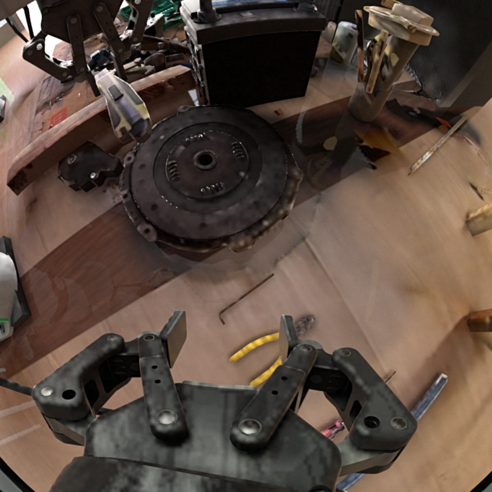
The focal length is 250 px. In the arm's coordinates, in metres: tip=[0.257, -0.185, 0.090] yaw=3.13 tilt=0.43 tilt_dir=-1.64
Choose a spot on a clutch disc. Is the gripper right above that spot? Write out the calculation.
Clutch disc: at (223, 153)
Where the gripper would land: (237, 316)
Error right in the picture ≈ -0.031 m
Error up in the picture ≈ 0.211 m
Picture right, in the arm's axes = (cos(yaw), sin(yaw)) = (cos(3.13), sin(3.13)) = (-1.000, 0.012)
Picture up, in the arm's axes = (-sin(yaw), cos(yaw)) = (-0.012, -1.000)
Move = error right × picture right + error up × picture up = -0.031 × (-1.000, 0.012) + 0.211 × (-0.012, -1.000) = (0.028, -0.211) m
Goal = tip + move = (0.257, -0.185) + (0.028, -0.211) = (0.285, -0.396) m
Distance to move = √(0.028² + (-0.211)²) = 0.213 m
Lined up (within 0.02 m)? 0.213 ≥ 0.02, so no
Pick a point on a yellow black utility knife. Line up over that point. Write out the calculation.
Yellow black utility knife: at (116, 97)
Where the gripper would land: (237, 316)
Error right in the picture ≈ -0.127 m
Error up in the picture ≈ 0.192 m
Picture right, in the arm's axes = (cos(yaw), sin(yaw)) = (cos(3.13), sin(3.13)) = (-1.000, 0.012)
Picture up, in the arm's axes = (-sin(yaw), cos(yaw)) = (-0.012, -1.000)
Move = error right × picture right + error up × picture up = -0.127 × (-1.000, 0.012) + 0.192 × (-0.012, -1.000) = (0.125, -0.194) m
Goal = tip + move = (0.257, -0.185) + (0.125, -0.194) = (0.382, -0.379) m
Distance to move = √(0.125² + (-0.194)²) = 0.231 m
Lined up before moving (within 0.02 m)? 0.231 ≥ 0.02, so no
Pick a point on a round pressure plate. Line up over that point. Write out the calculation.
Round pressure plate: at (249, 239)
Where the gripper would land: (237, 316)
Error right in the picture ≈ 0.010 m
Error up in the picture ≈ 0.092 m
Picture right, in the arm's axes = (cos(yaw), sin(yaw)) = (cos(3.13), sin(3.13)) = (-1.000, 0.012)
Picture up, in the arm's axes = (-sin(yaw), cos(yaw)) = (-0.012, -1.000)
Move = error right × picture right + error up × picture up = 0.010 × (-1.000, 0.012) + 0.092 × (-0.012, -1.000) = (-0.011, -0.092) m
Goal = tip + move = (0.257, -0.185) + (-0.011, -0.092) = (0.246, -0.277) m
Distance to move = √((-0.011)² + (-0.092)²) = 0.093 m
Lined up before moving (within 0.02 m)? 0.093 ≥ 0.02, so no
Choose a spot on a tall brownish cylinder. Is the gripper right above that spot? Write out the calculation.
Tall brownish cylinder: at (377, 85)
Where the gripper would land: (237, 316)
Error right in the picture ≈ 0.213 m
Error up in the picture ≈ 0.357 m
Picture right, in the arm's axes = (cos(yaw), sin(yaw)) = (cos(3.13), sin(3.13)) = (-1.000, 0.012)
Picture up, in the arm's axes = (-sin(yaw), cos(yaw)) = (-0.012, -1.000)
Move = error right × picture right + error up × picture up = 0.213 × (-1.000, 0.012) + 0.357 × (-0.012, -1.000) = (-0.217, -0.354) m
Goal = tip + move = (0.257, -0.185) + (-0.217, -0.354) = (0.040, -0.539) m
Distance to move = √((-0.217)² + (-0.354)²) = 0.415 m
Lined up (within 0.02 m)? 0.415 ≥ 0.02, so no
